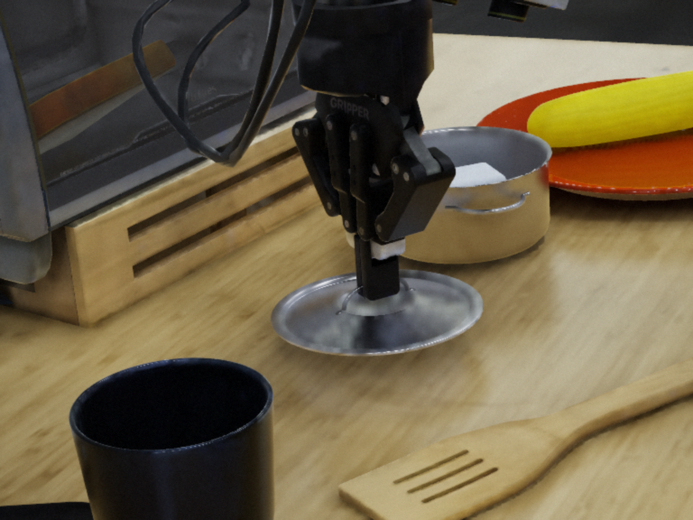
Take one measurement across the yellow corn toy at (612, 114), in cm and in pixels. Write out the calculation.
True span ≈ 4.1 cm
Opposite edges: (607, 85), (617, 140)
Span in the image = sqrt((617 - 607)^2 + (140 - 85)^2) = 56 px
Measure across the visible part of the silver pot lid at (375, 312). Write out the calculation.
True span ≈ 12.1 cm
Opposite edges: (270, 319), (483, 306)
Span in the image = sqrt((483 - 270)^2 + (319 - 306)^2) = 213 px
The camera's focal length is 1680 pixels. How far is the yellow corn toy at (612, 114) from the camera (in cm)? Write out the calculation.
Depth = focal length * true span / span in the image = 1680 * 4.1 / 56 = 123.0 cm
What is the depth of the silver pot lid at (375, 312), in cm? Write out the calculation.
Depth = focal length * true span / span in the image = 1680 * 12.1 / 213 = 95.4 cm
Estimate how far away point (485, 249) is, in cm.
105.7
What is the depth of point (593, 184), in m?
1.139
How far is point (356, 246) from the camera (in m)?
0.942
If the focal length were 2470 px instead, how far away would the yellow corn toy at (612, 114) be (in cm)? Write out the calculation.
Depth = focal length * true span / span in the image = 2470 * 4.1 / 56 = 180.8 cm
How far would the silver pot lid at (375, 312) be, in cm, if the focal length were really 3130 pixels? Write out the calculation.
Depth = focal length * true span / span in the image = 3130 * 12.1 / 213 = 177.8 cm
